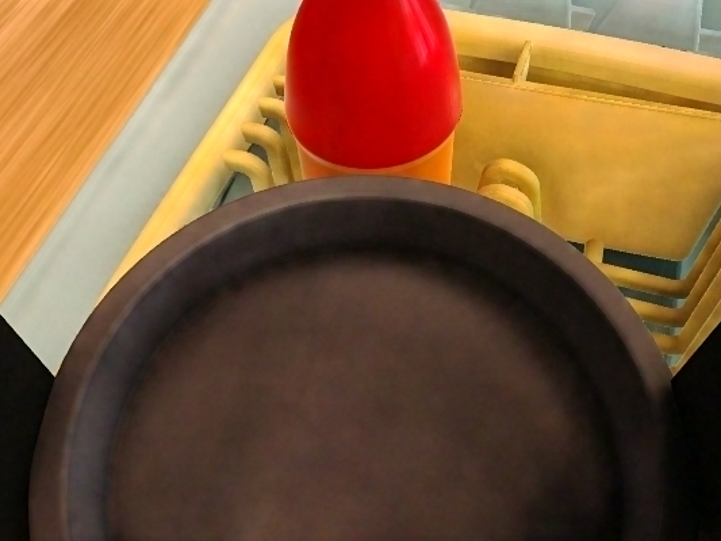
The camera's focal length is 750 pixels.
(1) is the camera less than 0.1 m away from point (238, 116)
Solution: No
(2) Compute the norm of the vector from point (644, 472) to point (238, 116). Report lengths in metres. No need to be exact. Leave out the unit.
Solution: 0.12
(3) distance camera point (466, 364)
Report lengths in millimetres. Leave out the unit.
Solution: 90
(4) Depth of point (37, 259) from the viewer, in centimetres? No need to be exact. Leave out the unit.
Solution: 16
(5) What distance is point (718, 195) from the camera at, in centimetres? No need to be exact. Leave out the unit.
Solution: 18
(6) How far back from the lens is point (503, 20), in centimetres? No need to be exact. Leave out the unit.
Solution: 19
